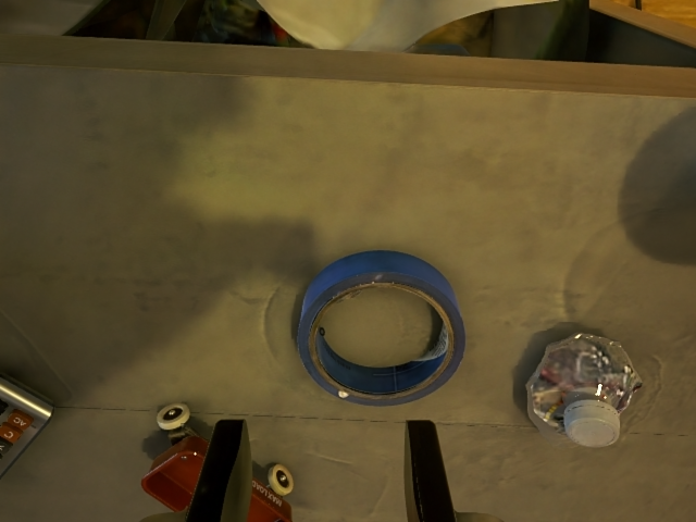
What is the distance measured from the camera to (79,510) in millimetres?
453

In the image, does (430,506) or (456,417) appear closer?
(430,506)

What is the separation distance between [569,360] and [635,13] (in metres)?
0.43

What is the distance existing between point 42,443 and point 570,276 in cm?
36.5

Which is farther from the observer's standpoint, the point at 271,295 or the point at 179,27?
the point at 179,27

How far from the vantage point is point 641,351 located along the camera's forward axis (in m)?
0.38

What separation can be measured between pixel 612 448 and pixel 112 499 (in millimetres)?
358

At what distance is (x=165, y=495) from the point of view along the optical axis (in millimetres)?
387

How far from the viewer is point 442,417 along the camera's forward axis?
0.40m

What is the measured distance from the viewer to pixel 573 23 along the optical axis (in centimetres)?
62.4

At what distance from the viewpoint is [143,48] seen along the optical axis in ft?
1.13

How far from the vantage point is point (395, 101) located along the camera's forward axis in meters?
0.30

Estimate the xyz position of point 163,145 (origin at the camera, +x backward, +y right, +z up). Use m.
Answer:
(-0.314, -0.095, 0.060)

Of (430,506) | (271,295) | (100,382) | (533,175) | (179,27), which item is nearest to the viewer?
(430,506)

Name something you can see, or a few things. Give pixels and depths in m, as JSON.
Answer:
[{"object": "clear bottle", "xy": [560, 380], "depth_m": 0.348}, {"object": "blue tape roll", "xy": [387, 262], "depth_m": 0.329}]

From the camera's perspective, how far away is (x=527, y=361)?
0.38 meters

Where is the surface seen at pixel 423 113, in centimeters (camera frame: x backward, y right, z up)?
(-30.4, 3.8, 7.4)

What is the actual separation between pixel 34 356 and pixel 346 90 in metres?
0.26
